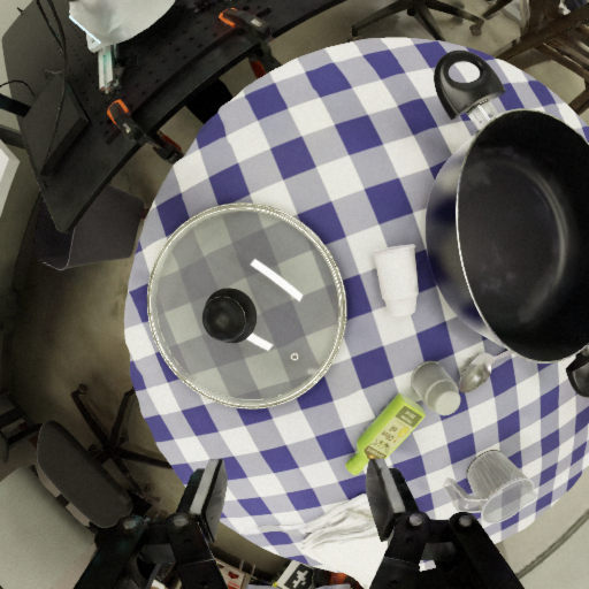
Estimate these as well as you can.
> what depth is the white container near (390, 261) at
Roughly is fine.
The distance from the camera to the white container near (390, 261) is 11 inches.
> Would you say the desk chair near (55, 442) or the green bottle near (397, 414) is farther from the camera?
Out of the desk chair near (55, 442) and the green bottle near (397, 414), the one further from the camera is the desk chair.
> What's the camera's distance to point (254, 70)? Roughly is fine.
The estimated depth of point (254, 70) from the camera is 16 inches.
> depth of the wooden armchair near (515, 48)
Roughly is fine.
Along the camera's viewing axis, the wooden armchair near (515, 48) is 23 inches out.
